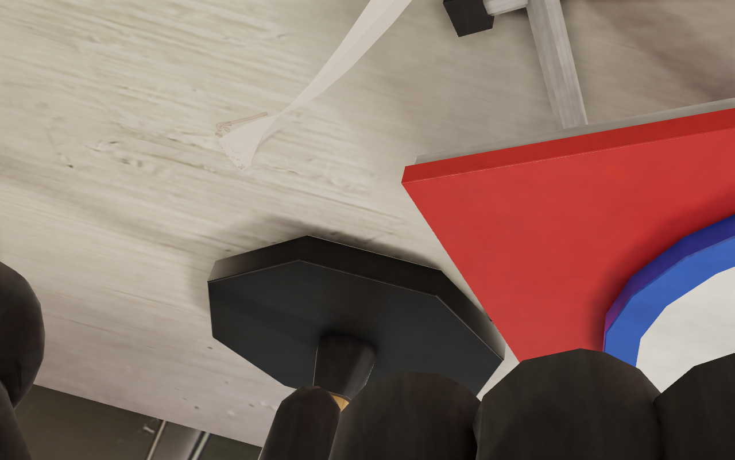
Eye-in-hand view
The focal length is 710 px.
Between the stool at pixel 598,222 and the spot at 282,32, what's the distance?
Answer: 123 mm
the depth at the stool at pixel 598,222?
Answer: 147 mm
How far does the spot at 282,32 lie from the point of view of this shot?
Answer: 224 mm
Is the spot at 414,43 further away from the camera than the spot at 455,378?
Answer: no
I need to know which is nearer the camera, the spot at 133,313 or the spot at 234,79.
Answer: the spot at 234,79
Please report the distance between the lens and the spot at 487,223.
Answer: 155 mm
